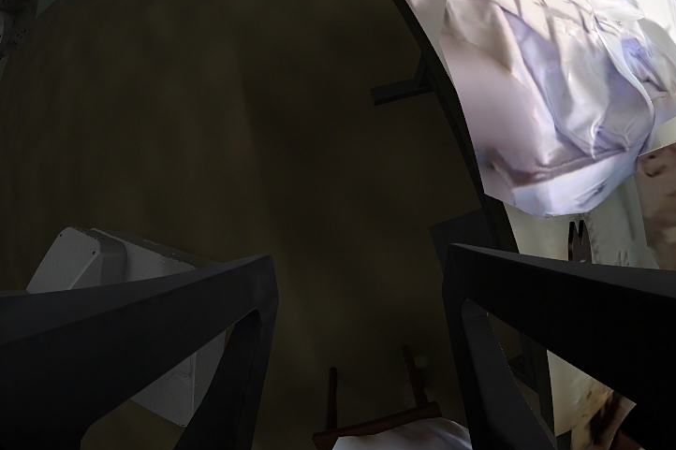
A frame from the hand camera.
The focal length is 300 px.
Input: Does the white fabric near (509, 36) lie on the left-hand or right-hand side of the gripper?
Output: right
Input: In 3D, how far are the fingertips from the thread snips in cm? Just the number.
Output: 20.8
Input: left/right + up/down from the tool axis to the spot at pixel (593, 140)
In cm, please. Just the number. Use signs: + is right and down.
Output: [17.5, -2.7]
Input: Looking at the gripper, is the spot at pixel (580, 43) off to its left or its right?
Output: right
Input: Specify the displacement of the fingertips to the spot at pixel (628, 92), resolved along the gripper's left-right, up-down and forward-back axes. In cm, please. Just the number. Count right and down and forward as positive.
Output: [21.3, -7.1, 11.5]
